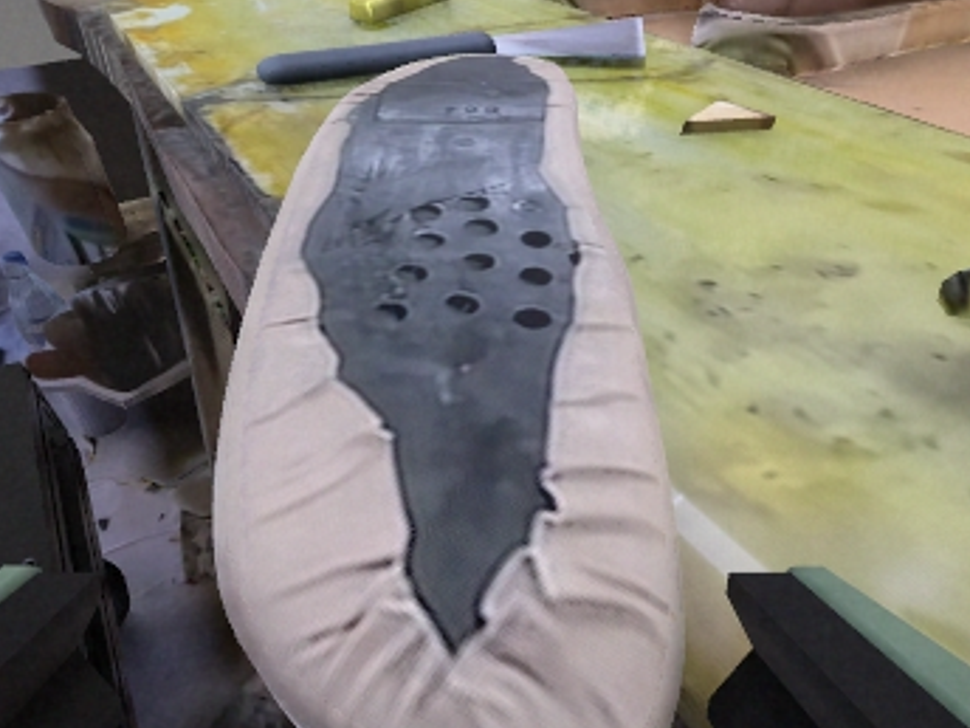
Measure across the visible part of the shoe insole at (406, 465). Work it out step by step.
Real span ≈ 7.4 cm
Edge pixels: (214, 493), (659, 429)
Span in the image = √((659 - 214)² + (493 - 429)²) = 450 px
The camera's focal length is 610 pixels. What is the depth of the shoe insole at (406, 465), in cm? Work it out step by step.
Depth = focal length × real span / span in the image = 610 × 7.4 / 450 = 10.0 cm
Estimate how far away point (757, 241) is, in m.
0.190
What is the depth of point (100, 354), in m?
0.725
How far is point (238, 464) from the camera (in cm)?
10.0
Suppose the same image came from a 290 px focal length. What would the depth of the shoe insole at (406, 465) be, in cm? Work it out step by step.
Depth = focal length × real span / span in the image = 290 × 7.4 / 450 = 4.8 cm
